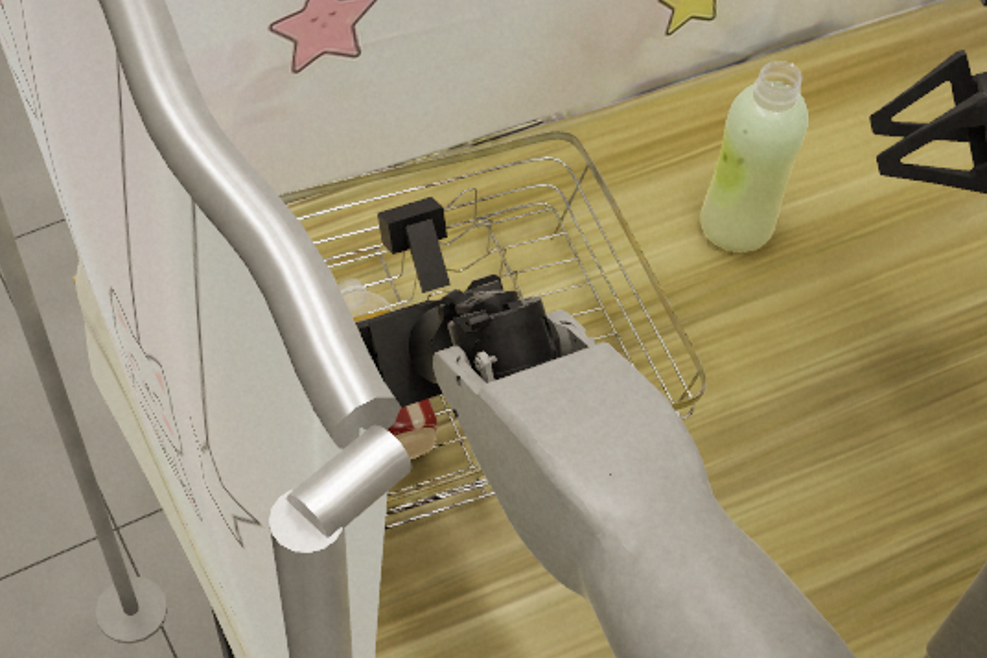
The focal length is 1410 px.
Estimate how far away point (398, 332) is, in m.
1.004
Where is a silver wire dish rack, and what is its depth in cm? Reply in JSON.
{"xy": [481, 153], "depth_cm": 128.5}
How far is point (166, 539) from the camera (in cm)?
204.1
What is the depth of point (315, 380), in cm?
43.0
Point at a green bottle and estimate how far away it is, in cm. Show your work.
Position in the image: (761, 164)
Edge pixels: (722, 144), (792, 167)
Size in the image = √((792 − 722)² + (167 − 144)²) = 74 px
Actual size ≈ 6.5 cm
Distance from the camera = focal length × actual size ÷ size in the image = 1410 × 6.5 ÷ 74 = 123.9 cm
